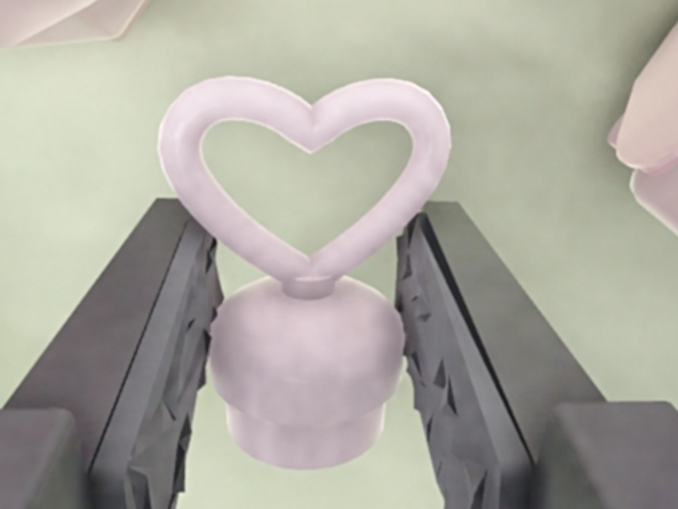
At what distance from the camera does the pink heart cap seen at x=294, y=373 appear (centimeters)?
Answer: Around 6.0 centimeters.
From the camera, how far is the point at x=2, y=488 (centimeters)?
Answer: Around 2.8 centimeters.
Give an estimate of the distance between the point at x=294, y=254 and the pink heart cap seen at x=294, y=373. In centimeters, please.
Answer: My estimate is 1.3 centimeters.
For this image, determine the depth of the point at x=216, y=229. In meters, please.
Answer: It's 0.062 meters away.
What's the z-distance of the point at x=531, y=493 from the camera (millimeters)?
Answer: About 38 millimeters.
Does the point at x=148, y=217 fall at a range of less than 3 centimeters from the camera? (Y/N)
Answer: N.
